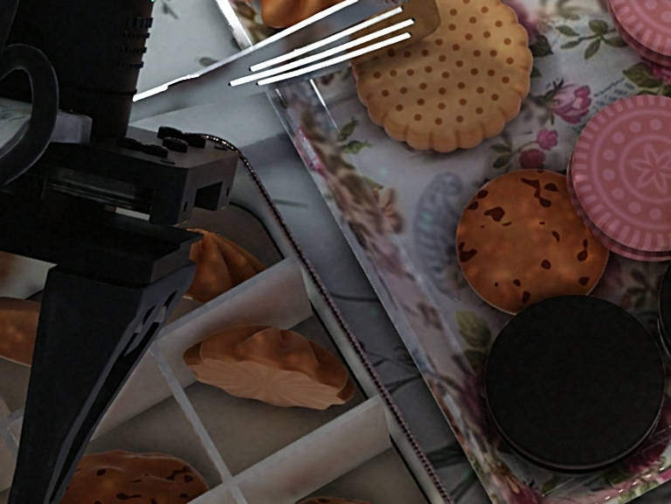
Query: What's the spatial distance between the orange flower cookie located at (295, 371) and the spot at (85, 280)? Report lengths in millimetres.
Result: 118 mm.
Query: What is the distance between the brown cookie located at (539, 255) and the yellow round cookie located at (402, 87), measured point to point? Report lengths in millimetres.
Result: 65 mm.
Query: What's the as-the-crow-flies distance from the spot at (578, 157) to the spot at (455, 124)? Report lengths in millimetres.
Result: 38 mm.
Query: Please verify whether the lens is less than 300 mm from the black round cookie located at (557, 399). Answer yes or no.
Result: No.
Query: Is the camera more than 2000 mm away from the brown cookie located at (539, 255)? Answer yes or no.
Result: No.
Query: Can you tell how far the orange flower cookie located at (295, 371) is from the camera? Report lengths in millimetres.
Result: 627 mm.
